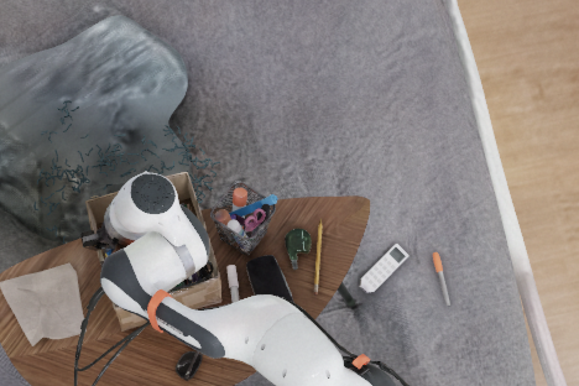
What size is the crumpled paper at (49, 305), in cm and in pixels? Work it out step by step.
Physical size ≈ 12.5 cm
Edge pixels: (15, 314), (80, 297)
Apparent size = √((80 − 15)² + (314 − 297)²) = 67 px
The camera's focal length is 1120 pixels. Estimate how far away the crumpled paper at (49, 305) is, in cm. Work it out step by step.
Distance from the camera = focal length × physical size ÷ apparent size = 1120 × 12.5 ÷ 67 = 209.0 cm
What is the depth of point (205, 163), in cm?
271.1
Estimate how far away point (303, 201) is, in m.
2.22
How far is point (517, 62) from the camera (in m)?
3.40
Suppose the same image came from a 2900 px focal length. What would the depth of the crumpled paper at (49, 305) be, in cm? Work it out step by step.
Distance from the camera = focal length × physical size ÷ apparent size = 2900 × 12.5 ÷ 67 = 541.0 cm
